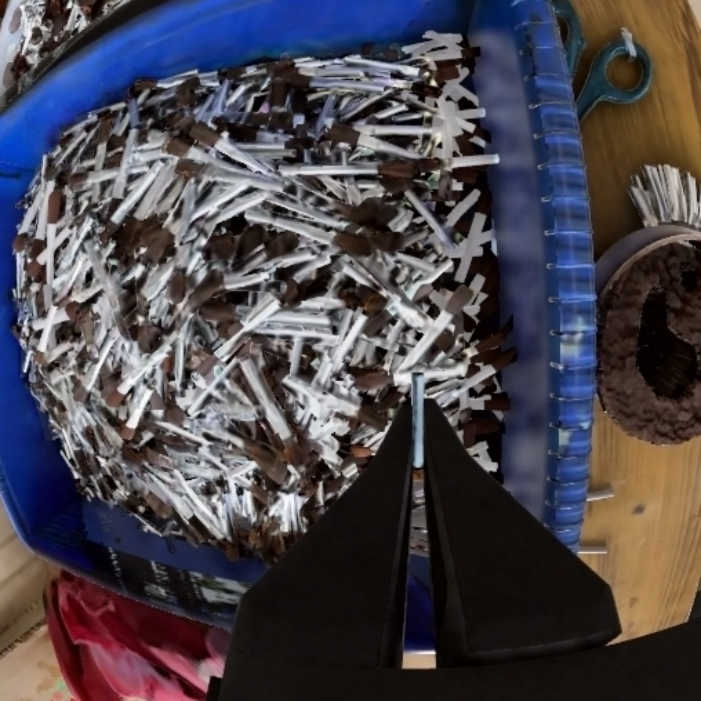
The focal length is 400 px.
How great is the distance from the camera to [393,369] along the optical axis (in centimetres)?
13.9

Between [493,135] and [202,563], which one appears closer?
[493,135]

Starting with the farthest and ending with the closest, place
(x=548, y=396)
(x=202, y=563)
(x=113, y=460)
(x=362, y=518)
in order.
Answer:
(x=202, y=563), (x=113, y=460), (x=548, y=396), (x=362, y=518)

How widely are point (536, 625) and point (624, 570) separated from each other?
0.701 feet

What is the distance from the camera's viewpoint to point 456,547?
1.93 inches

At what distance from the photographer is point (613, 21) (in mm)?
114

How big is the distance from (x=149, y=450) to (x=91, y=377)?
3.7 centimetres

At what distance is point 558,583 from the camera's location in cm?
3.9

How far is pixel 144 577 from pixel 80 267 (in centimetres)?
14.9

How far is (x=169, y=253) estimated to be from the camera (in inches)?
4.60

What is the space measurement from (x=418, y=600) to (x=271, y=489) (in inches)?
2.94

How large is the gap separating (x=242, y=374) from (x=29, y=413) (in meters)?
0.199

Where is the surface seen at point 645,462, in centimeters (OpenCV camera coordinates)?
(14.3, 5.8, 15.5)

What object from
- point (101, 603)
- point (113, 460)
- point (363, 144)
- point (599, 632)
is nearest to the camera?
point (599, 632)

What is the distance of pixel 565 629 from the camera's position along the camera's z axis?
0.032m

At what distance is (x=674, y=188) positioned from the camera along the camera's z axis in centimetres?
11.8

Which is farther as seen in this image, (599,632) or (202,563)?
(202,563)

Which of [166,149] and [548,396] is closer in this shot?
[548,396]

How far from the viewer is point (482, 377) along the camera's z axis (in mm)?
133

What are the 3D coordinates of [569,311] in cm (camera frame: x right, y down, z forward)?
(5.3, -0.9, 8.7)

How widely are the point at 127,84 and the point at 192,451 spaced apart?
171 mm

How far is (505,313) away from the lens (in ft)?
0.455

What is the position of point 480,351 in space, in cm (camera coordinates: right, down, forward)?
(4.4, 0.0, 13.3)
